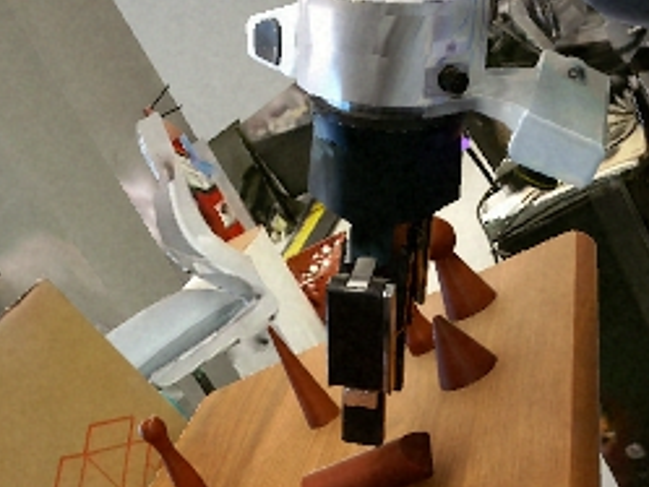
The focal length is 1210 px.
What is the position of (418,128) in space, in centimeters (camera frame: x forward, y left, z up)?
(55.5, -4.2, 5.2)

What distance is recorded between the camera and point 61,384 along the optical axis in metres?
0.907

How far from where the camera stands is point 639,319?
1891mm

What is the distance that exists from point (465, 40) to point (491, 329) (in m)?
0.307

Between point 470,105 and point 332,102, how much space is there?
2.62 inches

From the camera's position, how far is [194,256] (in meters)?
2.471

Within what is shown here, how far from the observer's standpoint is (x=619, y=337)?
189.8cm

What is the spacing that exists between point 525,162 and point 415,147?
57 millimetres

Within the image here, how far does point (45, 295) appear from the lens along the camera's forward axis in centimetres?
96.1

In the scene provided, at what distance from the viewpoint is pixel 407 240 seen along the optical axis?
618 millimetres

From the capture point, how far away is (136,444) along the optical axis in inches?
36.62

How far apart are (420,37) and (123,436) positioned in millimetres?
498

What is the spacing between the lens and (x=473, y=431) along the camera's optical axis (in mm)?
685

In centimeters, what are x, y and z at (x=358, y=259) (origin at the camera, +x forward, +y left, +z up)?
(57.2, -1.6, -0.7)
